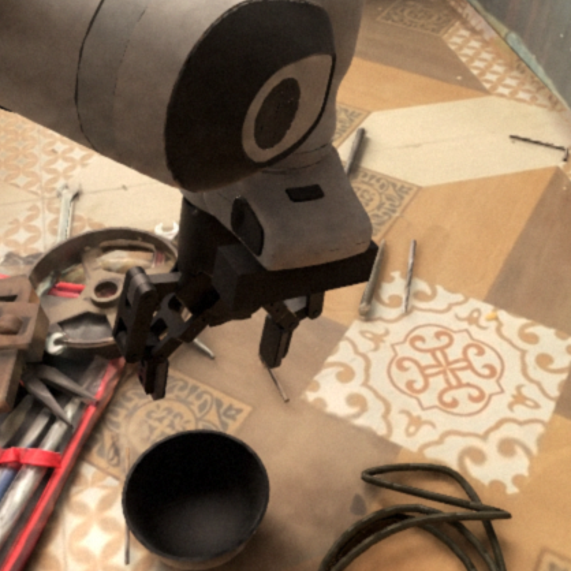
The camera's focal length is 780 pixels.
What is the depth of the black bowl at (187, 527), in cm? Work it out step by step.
True size ~ 10.1 cm
Edge pixels: (148, 550), (245, 443)
Size in the image = sqrt((245 - 148)**2 + (550 - 443)**2) = 144 px
Depth = focal length * true size / size in the image = 780 * 10.1 / 144 = 54.7 cm
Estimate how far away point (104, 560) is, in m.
0.547
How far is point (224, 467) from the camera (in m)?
0.586
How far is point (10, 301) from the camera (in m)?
0.678
